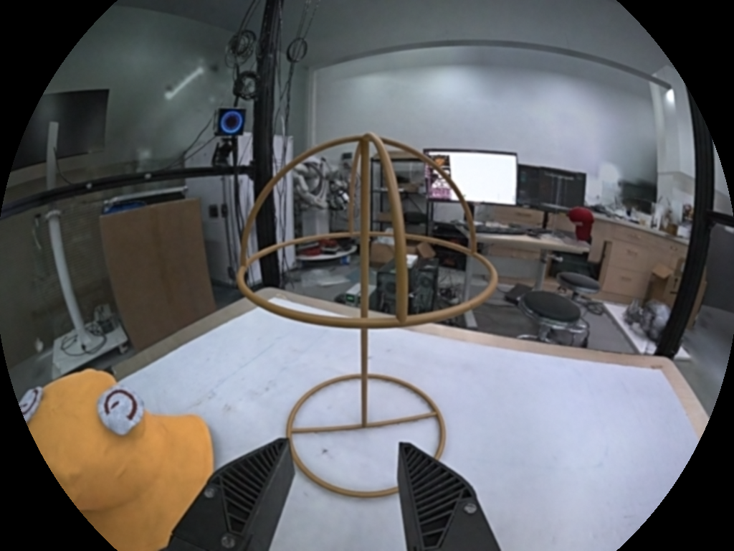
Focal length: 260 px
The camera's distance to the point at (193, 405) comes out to 8.9 inches.
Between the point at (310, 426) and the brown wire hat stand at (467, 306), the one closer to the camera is the brown wire hat stand at (467, 306).
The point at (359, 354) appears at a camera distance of 13.7 inches.
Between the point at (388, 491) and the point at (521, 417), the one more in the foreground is the point at (388, 491).
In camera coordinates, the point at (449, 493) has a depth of 2.7 inches.
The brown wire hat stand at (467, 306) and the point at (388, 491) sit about 6.7 inches from each other.
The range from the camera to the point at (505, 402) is 9.5 inches.
